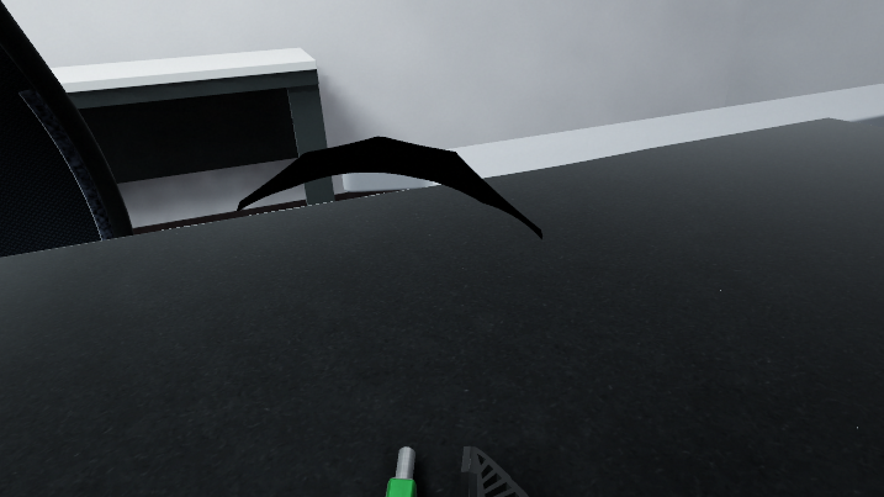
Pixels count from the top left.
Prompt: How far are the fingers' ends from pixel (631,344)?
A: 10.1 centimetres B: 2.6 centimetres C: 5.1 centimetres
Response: A: 10.1 centimetres

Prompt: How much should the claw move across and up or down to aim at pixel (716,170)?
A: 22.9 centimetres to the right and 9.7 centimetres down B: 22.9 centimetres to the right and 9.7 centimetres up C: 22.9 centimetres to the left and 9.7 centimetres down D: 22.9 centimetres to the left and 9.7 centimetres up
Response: B: 22.9 centimetres to the right and 9.7 centimetres up

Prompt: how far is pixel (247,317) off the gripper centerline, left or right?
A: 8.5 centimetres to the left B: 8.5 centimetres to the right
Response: A: 8.5 centimetres to the left

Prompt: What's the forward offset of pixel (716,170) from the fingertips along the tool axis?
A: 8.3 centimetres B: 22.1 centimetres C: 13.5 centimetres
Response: B: 22.1 centimetres

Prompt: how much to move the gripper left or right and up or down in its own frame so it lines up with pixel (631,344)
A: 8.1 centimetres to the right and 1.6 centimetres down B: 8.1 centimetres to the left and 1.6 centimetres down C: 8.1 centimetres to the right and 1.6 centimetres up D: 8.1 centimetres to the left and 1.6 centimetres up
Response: C: 8.1 centimetres to the right and 1.6 centimetres up

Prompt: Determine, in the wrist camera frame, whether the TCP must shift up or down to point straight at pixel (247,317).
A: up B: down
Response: A: up

